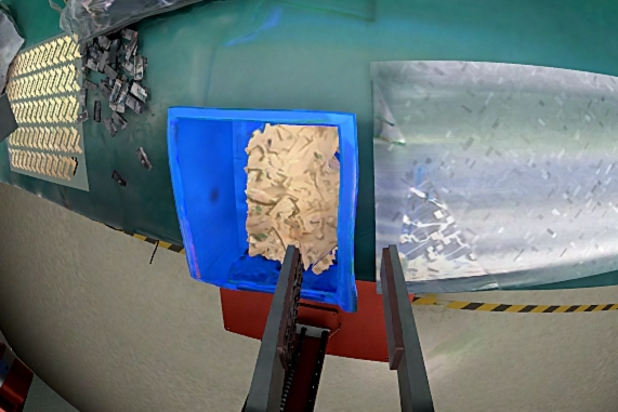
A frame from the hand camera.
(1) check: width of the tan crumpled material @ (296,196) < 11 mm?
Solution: No
